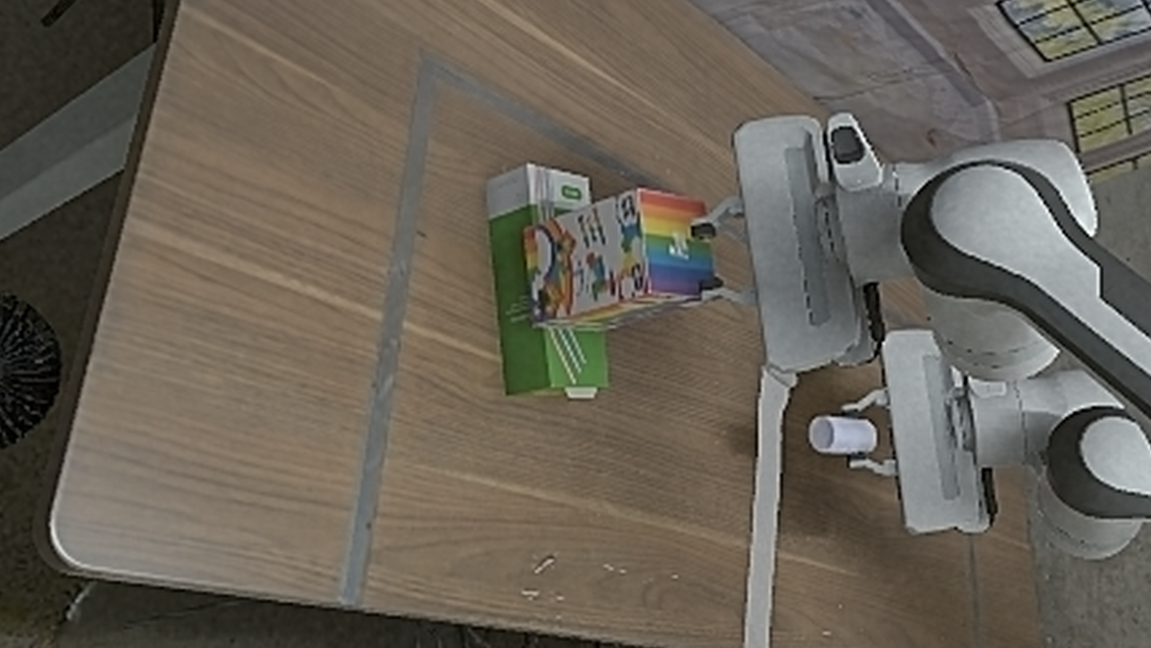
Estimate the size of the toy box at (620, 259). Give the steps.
Real span ≈ 14.3 cm
Edges: (530, 283), (693, 240)
Apparent span = √((693 − 530)² + (283 − 240)²) = 169 px
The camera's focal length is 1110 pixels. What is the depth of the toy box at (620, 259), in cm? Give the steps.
Depth = focal length × real span ÷ apparent span = 1110 × 14.3 ÷ 169 = 93.9 cm
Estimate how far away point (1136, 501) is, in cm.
92.9
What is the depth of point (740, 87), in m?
1.39
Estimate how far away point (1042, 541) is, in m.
1.76
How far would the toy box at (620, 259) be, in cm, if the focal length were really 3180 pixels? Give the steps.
Depth = focal length × real span ÷ apparent span = 3180 × 14.3 ÷ 169 = 269.1 cm
